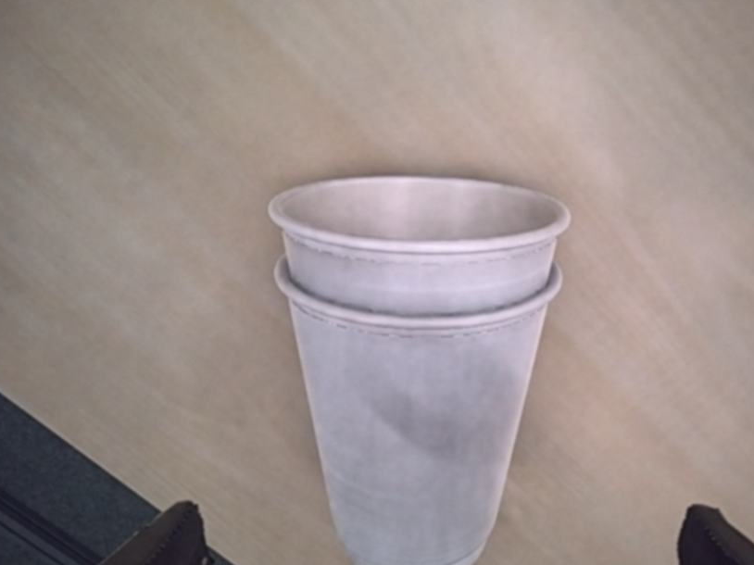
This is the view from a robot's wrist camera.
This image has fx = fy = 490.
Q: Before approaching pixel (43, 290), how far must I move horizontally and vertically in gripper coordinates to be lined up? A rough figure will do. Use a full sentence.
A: The gripper should go 16 centimeters to the left and 1 centimeter down.
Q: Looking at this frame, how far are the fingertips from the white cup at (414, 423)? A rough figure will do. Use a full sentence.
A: The separation between the fingertips and the white cup at (414, 423) measures 4 centimeters.
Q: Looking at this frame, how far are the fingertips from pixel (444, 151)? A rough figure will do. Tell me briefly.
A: The separation between the fingertips and pixel (444, 151) measures 14 centimeters.
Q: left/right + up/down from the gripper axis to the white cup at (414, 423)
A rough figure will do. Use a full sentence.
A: It's 1 centimeter left and 1 centimeter down in the gripper's frame.
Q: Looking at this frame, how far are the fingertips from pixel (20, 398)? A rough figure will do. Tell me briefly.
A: The separation between the fingertips and pixel (20, 398) measures 22 centimeters.
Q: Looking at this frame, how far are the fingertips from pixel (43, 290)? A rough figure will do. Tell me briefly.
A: The separation between the fingertips and pixel (43, 290) measures 20 centimeters.
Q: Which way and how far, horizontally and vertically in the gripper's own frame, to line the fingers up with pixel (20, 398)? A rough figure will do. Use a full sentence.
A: Move the gripper 18 centimeters to the left and 6 centimeters down.
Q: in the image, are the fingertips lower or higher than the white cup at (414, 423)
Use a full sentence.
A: The fingertips are lower in the image.
